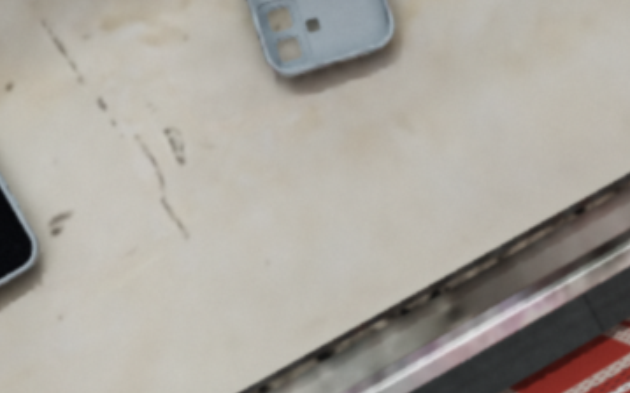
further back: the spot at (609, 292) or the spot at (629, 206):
The spot at (609, 292).
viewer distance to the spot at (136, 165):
579 mm.
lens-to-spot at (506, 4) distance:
590 mm.
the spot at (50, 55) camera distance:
575 mm.
